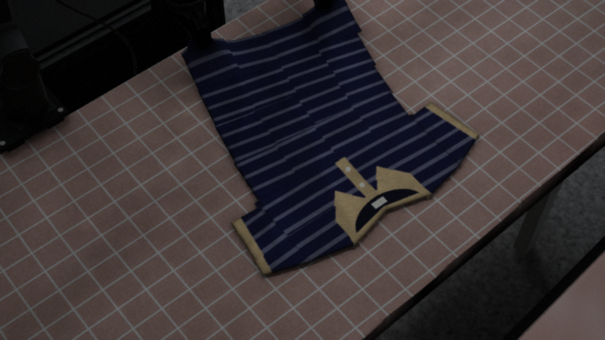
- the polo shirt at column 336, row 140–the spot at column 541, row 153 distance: 0.32 m
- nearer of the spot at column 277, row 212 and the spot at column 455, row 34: the spot at column 277, row 212
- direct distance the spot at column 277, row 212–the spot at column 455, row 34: 0.49 m
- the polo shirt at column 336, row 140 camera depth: 1.32 m
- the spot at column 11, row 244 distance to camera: 1.21 m
